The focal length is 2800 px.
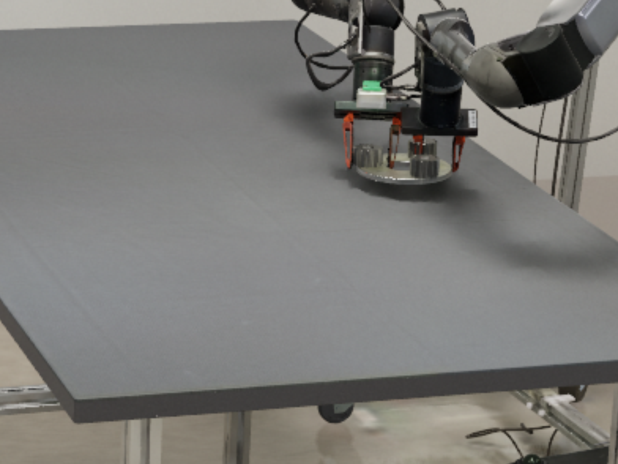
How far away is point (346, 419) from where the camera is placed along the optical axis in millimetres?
5620

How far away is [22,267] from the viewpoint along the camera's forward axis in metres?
3.620

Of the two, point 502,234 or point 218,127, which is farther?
point 218,127

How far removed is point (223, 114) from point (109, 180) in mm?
426

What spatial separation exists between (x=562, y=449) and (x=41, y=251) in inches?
82.16

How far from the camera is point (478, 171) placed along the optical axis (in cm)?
415.7

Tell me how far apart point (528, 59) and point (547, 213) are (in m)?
0.396

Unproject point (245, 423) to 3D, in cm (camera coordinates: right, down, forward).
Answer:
(-11.7, 35.0, 511.1)

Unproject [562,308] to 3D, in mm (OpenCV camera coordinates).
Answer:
(322, 97, 3564)

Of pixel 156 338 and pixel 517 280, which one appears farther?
pixel 517 280

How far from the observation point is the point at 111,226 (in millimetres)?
3808

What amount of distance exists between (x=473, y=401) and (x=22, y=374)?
0.937 m

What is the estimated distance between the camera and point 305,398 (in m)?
3.265

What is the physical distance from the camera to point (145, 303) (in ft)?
11.498

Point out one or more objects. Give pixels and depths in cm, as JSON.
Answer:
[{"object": "silver carrier plate", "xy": [372, 172], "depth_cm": 400.8}]

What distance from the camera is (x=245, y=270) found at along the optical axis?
365.1cm

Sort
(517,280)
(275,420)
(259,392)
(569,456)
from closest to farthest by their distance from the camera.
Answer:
(259,392)
(517,280)
(569,456)
(275,420)

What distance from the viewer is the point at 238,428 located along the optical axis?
5.123 metres
